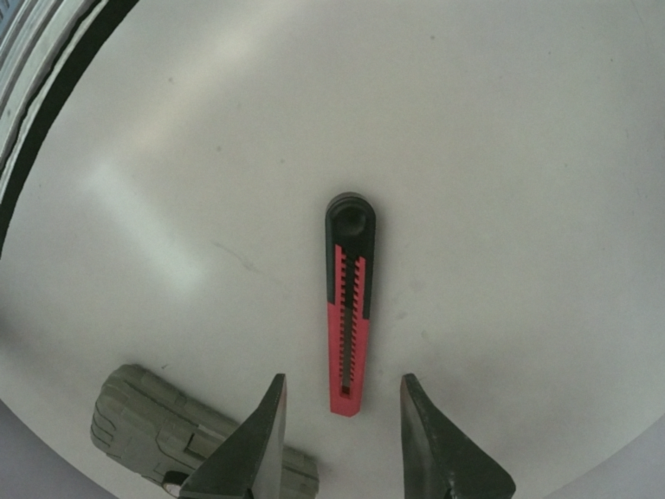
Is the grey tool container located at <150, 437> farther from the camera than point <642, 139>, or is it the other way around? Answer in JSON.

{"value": "grey tool container located at <150, 437>"}

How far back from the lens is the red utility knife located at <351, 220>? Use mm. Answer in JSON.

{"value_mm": 158}

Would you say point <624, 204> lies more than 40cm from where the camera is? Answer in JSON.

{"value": false}

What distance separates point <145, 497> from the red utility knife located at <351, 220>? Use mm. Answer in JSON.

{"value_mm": 547}

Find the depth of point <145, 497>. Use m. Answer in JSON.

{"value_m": 0.355}

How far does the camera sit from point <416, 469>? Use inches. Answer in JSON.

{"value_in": 4.4}

